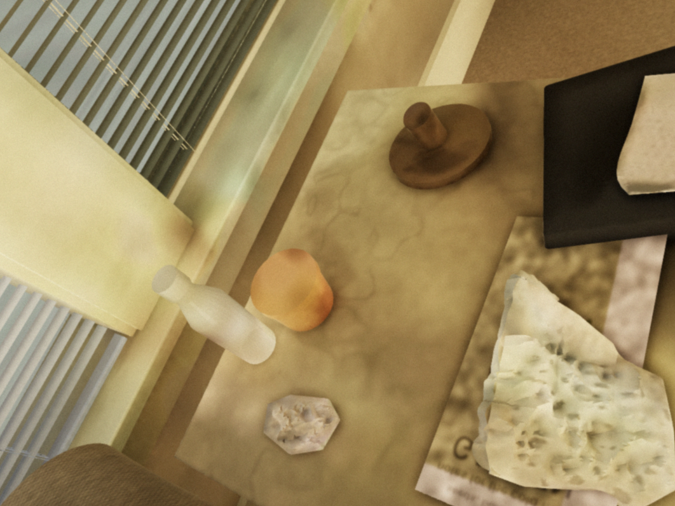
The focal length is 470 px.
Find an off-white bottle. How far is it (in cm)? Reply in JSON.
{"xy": [231, 331], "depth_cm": 42.2}
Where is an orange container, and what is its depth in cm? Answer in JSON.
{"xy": [298, 282], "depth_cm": 43.1}
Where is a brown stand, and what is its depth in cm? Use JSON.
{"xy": [418, 154], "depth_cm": 46.5}
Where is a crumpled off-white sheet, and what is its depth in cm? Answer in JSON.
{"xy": [564, 403], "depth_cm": 30.0}
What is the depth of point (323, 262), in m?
0.49
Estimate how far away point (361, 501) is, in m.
0.37
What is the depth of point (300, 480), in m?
0.40
